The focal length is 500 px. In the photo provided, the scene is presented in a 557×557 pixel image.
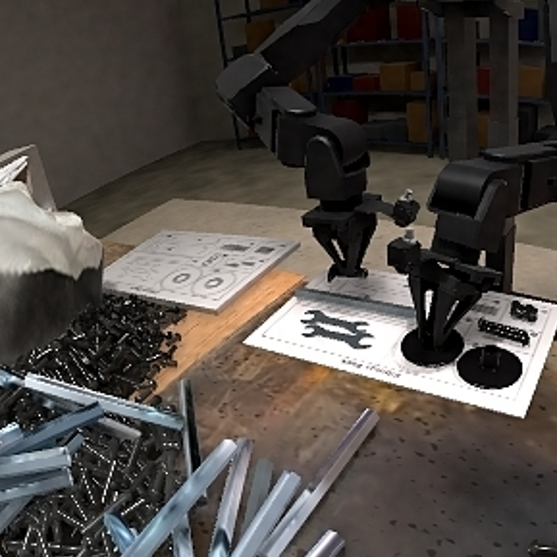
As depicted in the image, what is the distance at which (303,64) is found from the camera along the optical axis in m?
0.88

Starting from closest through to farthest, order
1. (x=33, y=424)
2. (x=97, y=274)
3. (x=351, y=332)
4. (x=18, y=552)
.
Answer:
1. (x=18, y=552)
2. (x=33, y=424)
3. (x=351, y=332)
4. (x=97, y=274)

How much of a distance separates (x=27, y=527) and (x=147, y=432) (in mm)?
173

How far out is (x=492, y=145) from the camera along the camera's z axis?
0.97 meters

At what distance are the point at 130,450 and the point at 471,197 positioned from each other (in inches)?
17.46

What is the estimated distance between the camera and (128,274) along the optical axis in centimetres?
92.8

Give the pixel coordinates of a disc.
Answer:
[424, 351]

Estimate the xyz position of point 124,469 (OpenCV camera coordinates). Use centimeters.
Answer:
(-16.4, 18.3, 47.0)

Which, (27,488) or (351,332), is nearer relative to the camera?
(27,488)

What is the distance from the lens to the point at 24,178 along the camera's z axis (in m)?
1.07

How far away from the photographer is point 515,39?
0.88 m

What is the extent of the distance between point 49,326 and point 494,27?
3.054 ft

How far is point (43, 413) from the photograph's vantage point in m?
0.51

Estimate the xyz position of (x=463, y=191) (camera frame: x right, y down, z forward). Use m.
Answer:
(0.189, -0.096, 0.497)

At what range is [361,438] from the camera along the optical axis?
0.46 meters

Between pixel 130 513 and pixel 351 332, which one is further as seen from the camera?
pixel 351 332

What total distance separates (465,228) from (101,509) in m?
0.46

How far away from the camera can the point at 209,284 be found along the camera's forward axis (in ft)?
2.65
